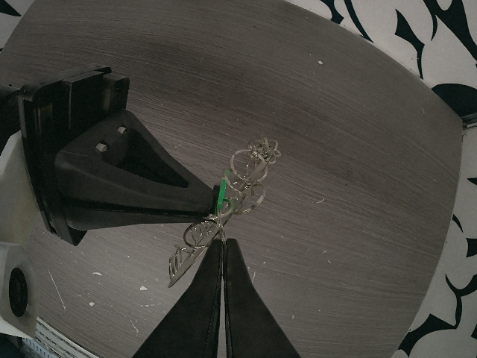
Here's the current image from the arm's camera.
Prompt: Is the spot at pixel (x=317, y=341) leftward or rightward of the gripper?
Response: right

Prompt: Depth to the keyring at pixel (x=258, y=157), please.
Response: roughly 14.4 cm

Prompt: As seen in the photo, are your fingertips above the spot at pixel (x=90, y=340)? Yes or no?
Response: yes

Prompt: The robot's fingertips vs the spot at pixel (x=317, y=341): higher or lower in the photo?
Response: higher

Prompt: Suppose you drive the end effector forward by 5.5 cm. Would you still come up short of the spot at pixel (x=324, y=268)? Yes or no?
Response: yes

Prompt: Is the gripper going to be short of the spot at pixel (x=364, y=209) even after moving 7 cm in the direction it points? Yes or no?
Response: yes

